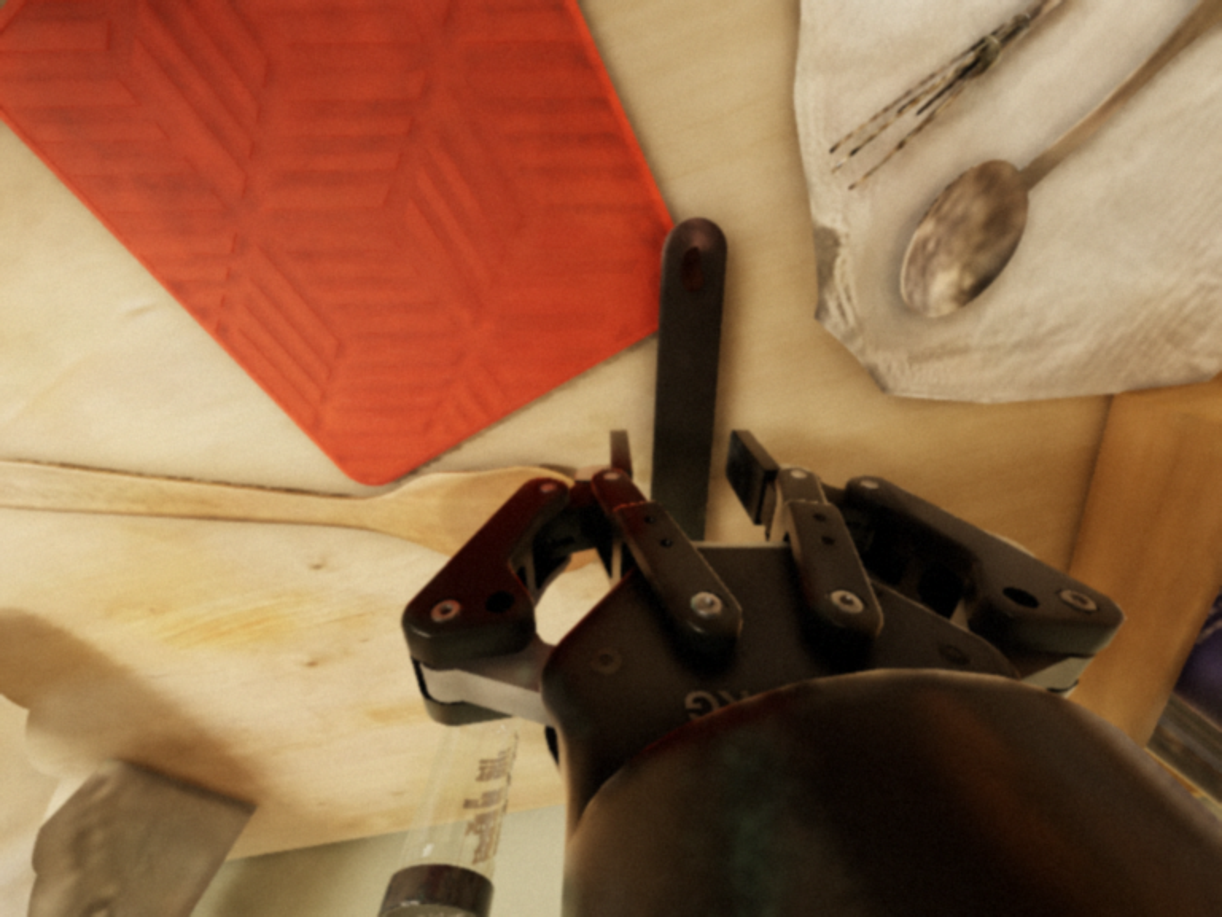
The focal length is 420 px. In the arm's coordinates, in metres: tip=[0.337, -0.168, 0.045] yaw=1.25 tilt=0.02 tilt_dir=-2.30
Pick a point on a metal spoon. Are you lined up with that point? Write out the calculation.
Metal spoon: pixel (944, 238)
Spot straight below the gripper: (670, 433)
Error right in the picture ≈ 0.096 m
Error up in the picture ≈ 0.078 m
Picture right, in the arm's axes = (cos(yaw), sin(yaw)) = (cos(1.25), sin(1.25)) = (0.315, 0.949)
Picture up, in the arm's axes = (-sin(yaw), cos(yaw)) = (-0.949, 0.315)
Move = error right · picture right + error up · picture up = 0.096 · (0.315, 0.949) + 0.078 · (-0.949, 0.315) = (-0.044, 0.116) m
Target = tip + move = (0.337, -0.168) + (-0.044, 0.116) = (0.293, -0.052) m
Distance to move = √((-0.044)² + 0.116²) = 0.124 m
Lined up (within 0.02 m)? 0.124 ≥ 0.02, so no
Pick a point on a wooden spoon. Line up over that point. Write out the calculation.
Wooden spoon: pixel (428, 500)
Spot straight below the gripper: (670, 433)
Error right in the picture ≈ -0.115 m
Error up in the picture ≈ -0.039 m
Picture right, in the arm's axes = (cos(yaw), sin(yaw)) = (cos(1.25), sin(1.25)) = (0.315, 0.949)
Picture up, in the arm's axes = (-sin(yaw), cos(yaw)) = (-0.949, 0.315)
Move = error right · picture right + error up · picture up = -0.115 · (0.315, 0.949) + (-0.039) · (-0.949, 0.315) = (0.001, -0.121) m
Target = tip + move = (0.337, -0.168) + (0.001, -0.121) = (0.338, -0.289) m
Distance to move = √(0.001² + (-0.121)²) = 0.121 m
Lined up before moving (within 0.02 m)? 0.121 ≥ 0.02, so no
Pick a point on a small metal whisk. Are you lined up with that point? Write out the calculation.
Small metal whisk: pixel (987, 51)
Spot straight below the gripper: (670, 433)
Error right in the picture ≈ 0.091 m
Error up in the picture ≈ 0.130 m
Picture right, in the arm's axes = (cos(yaw), sin(yaw)) = (cos(1.25), sin(1.25)) = (0.315, 0.949)
Picture up, in the arm's axes = (-sin(yaw), cos(yaw)) = (-0.949, 0.315)
Move = error right · picture right + error up · picture up = 0.091 · (0.315, 0.949) + 0.130 · (-0.949, 0.315) = (-0.095, 0.127) m
Target = tip + move = (0.337, -0.168) + (-0.095, 0.127) = (0.242, -0.041) m
Distance to move = √((-0.095)² + 0.127²) = 0.159 m
Lined up (within 0.02 m)? 0.159 ≥ 0.02, so no
